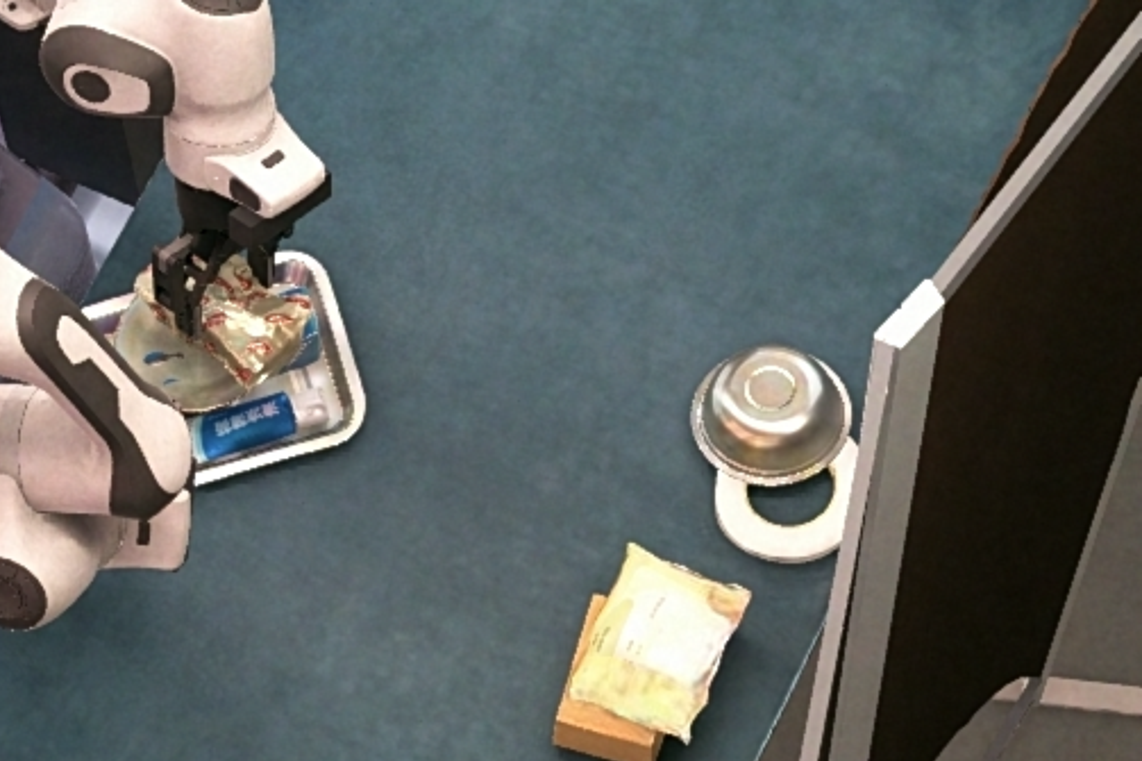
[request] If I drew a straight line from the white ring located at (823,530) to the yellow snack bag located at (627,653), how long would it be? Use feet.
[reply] Going straight from the white ring located at (823,530) to the yellow snack bag located at (627,653) covers 0.7 feet.
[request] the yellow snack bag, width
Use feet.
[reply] The breadth of the yellow snack bag is about 0.3 feet.
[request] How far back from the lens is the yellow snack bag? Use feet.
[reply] Judging by eye, the yellow snack bag is 12.8 feet from the camera.
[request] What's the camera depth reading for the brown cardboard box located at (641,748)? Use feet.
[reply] The camera sees the brown cardboard box located at (641,748) at a depth of 12.8 feet.
